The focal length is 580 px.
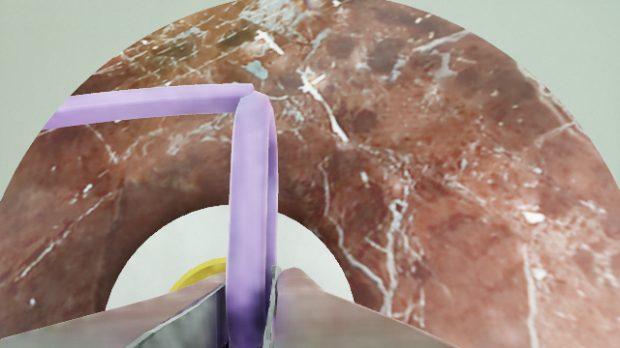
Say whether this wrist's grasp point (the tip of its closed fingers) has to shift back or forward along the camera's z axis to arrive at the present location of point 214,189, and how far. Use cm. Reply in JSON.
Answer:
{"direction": "forward", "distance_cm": 7.3}

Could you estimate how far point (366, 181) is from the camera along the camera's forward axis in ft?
0.613

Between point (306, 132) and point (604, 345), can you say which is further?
point (306, 132)

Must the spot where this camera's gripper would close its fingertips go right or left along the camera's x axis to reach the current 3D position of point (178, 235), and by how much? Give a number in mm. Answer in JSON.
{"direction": "left", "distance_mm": 29}

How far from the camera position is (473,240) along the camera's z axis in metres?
0.179

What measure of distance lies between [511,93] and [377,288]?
0.255ft

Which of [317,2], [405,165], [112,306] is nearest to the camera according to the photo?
[112,306]

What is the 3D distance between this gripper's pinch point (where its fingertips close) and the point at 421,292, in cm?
7.3

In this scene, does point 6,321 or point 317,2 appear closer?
point 6,321

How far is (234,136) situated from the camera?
9.4cm

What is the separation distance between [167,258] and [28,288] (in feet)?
0.171

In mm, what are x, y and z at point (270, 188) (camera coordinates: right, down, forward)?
(-8, 3, 122)

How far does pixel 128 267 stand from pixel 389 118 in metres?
0.094

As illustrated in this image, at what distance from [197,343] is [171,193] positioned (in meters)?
0.121

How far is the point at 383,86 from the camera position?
0.196 meters

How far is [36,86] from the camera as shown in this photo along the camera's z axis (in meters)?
0.017

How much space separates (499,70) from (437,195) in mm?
49

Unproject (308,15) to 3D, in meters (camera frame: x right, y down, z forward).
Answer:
(-0.001, -0.056, 0.206)

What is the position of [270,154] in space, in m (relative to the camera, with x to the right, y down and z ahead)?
(-0.008, -0.004, 0.120)

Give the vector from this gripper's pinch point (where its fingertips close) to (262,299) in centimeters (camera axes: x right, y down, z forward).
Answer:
(0.3, -0.8, -3.1)

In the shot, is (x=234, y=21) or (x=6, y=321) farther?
(x=234, y=21)

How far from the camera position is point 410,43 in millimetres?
200

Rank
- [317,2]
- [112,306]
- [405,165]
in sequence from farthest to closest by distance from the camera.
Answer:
[317,2]
[405,165]
[112,306]

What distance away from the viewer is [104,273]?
0.185 meters

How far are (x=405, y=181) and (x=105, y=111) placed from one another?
0.350 ft

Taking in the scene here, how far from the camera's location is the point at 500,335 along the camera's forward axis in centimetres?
17.0

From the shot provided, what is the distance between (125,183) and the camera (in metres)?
0.194
